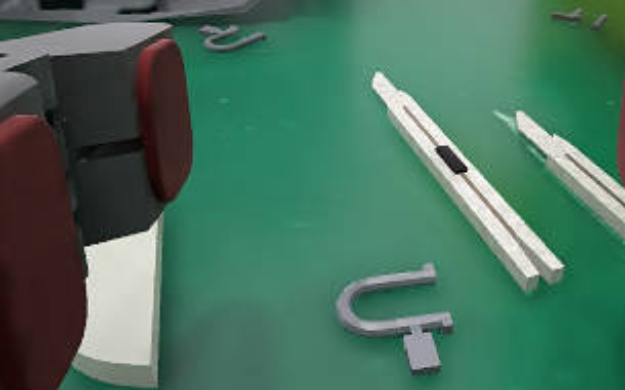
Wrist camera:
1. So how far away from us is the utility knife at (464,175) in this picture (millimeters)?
It's 234 millimeters away.
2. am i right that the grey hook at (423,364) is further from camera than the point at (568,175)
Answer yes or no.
No
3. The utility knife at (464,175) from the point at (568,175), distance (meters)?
Straight line: 0.043 meters.
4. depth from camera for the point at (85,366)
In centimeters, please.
Somewhere near 17.7 centimeters.
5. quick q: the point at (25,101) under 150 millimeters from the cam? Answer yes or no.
Yes
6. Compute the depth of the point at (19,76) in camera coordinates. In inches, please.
Depth: 3.2 inches.
